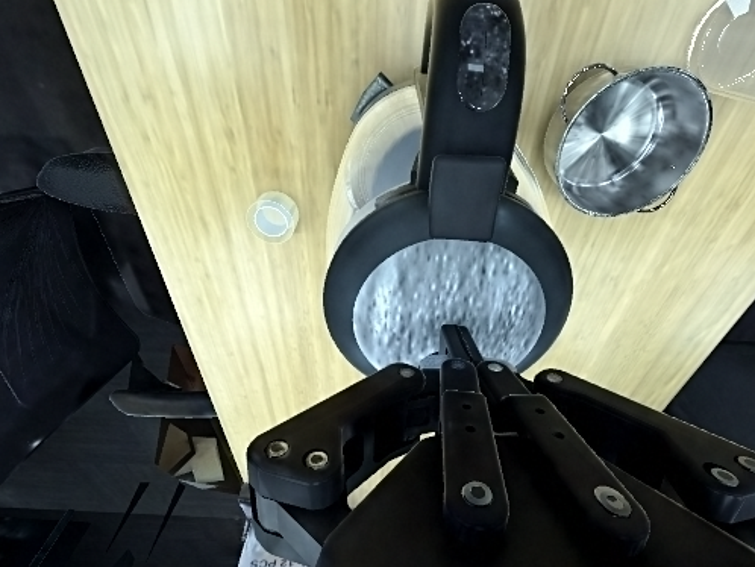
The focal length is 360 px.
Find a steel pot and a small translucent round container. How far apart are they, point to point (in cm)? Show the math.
Steel pot: pixel (599, 126), depth: about 34.5 cm
Small translucent round container: pixel (279, 219), depth: about 41.2 cm
Gap in the image plane: about 33.1 cm
Depth gap = 41.2 - 34.5 = 6.7 cm
Distance = sqrt(gap in the image plane^2 + depth gap^2) = sqrt(33.1^2 + 6.7^2) = 33.8 cm
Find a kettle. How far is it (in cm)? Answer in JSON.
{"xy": [417, 261], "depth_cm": 15.5}
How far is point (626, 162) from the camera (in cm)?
36.5
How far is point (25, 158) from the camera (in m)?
1.124
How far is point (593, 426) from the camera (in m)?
0.116
